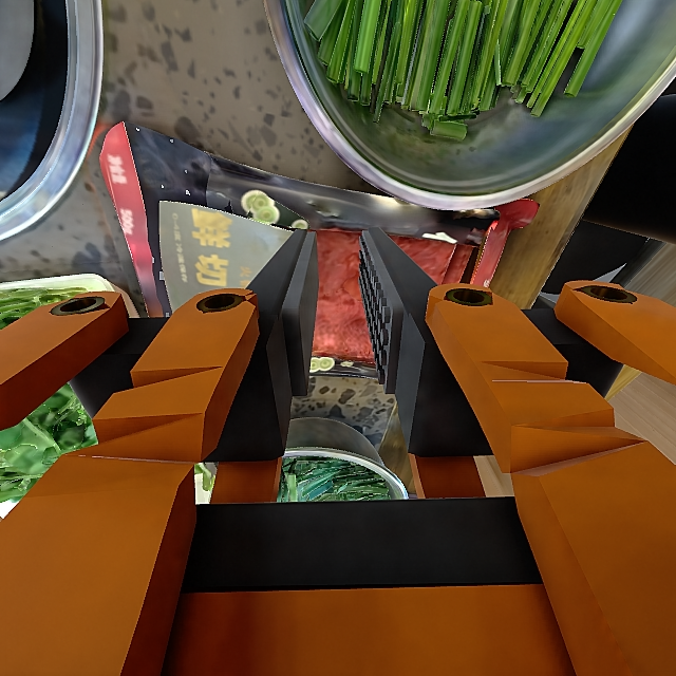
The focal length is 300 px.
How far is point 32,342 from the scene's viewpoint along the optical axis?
3.2cm

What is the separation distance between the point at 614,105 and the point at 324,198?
0.565ft

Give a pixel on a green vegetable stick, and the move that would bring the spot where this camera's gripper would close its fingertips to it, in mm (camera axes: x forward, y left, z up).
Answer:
[359,54], offset (58, -12, 130)

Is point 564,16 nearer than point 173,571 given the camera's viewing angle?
No

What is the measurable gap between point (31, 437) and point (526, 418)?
0.336m

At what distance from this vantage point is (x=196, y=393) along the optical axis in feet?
0.081

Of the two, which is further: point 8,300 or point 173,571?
point 8,300

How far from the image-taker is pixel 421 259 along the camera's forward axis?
0.232m

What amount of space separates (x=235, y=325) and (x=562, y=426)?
3.2 cm

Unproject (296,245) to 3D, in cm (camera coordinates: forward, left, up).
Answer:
(8.4, 1.2, 2.6)

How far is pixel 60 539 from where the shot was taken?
0.050 feet

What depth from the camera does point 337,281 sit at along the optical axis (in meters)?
0.236

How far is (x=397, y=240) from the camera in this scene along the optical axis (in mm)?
217

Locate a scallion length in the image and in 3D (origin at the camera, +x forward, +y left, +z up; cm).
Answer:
(443, 4), at (16.5, -5.8, 18.4)

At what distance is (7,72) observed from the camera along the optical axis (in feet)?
0.709

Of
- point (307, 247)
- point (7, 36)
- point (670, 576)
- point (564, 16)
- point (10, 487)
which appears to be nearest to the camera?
point (670, 576)

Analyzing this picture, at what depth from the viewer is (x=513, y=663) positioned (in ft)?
0.047

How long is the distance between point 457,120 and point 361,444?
289 mm

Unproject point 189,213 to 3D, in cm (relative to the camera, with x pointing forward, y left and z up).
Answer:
(19.7, 9.8, 8.2)
